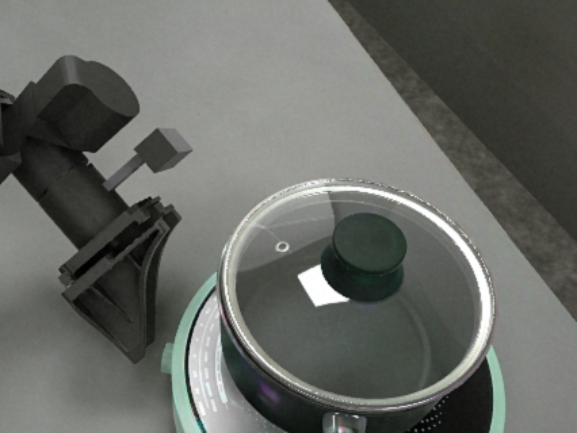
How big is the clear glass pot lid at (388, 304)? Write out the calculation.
Actual size ≈ 19.5 cm
Edges: (225, 250), (492, 339)
Size in pixels = √((492 - 225)² + (339 - 250)²) = 281 px
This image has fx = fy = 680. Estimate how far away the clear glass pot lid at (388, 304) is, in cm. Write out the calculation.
Distance = focal length · actual size / size in pixels = 680 · 19.5 / 281 = 47.2 cm
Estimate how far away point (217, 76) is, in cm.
88.2
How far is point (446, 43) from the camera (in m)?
1.929
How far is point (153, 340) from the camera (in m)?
0.610
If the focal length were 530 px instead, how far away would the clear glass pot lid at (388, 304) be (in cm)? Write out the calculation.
Distance = focal length · actual size / size in pixels = 530 · 19.5 / 281 = 36.8 cm
